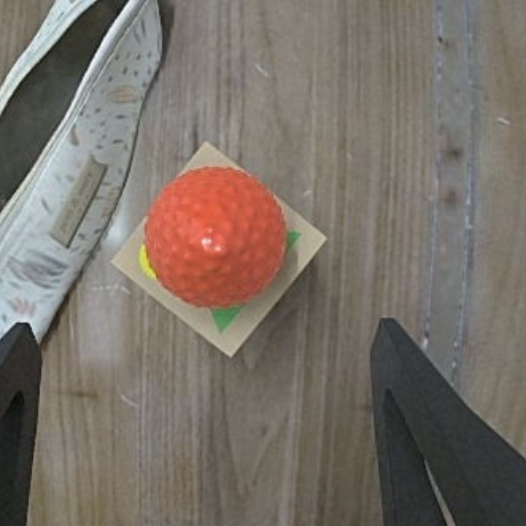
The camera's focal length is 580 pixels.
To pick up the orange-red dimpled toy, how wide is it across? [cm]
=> 3.8
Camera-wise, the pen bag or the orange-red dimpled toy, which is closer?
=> orange-red dimpled toy
